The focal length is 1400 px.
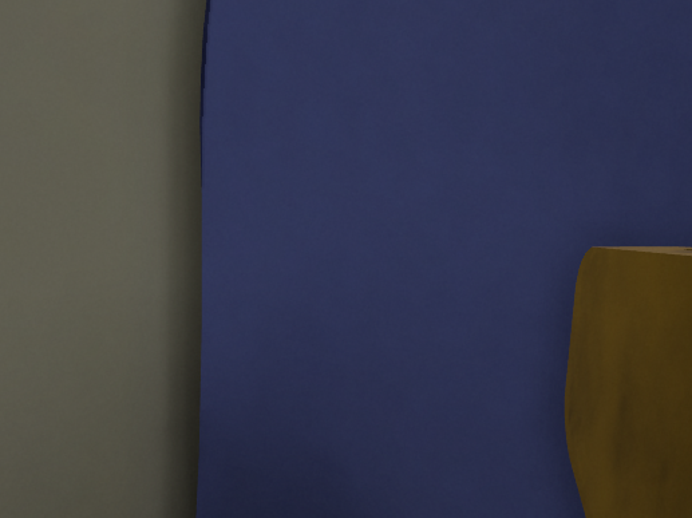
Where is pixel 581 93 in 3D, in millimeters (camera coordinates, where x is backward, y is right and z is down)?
(-128, 21, -15)

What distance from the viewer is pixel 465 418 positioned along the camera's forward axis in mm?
120

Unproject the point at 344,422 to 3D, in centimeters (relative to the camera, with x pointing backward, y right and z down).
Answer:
(-11.9, 0.0, 1.4)

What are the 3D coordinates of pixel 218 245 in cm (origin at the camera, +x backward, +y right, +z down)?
(-12.4, -1.1, -0.1)

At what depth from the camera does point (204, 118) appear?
0.13 m

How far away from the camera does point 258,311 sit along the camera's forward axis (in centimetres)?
12.2

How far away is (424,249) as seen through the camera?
0.12 meters

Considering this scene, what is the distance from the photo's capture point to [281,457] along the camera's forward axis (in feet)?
0.39

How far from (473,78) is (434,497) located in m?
0.04

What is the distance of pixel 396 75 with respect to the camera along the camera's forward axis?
0.13m

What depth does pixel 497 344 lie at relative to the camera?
122mm

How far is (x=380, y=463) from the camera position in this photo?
0.12 metres

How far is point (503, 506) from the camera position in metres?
0.12
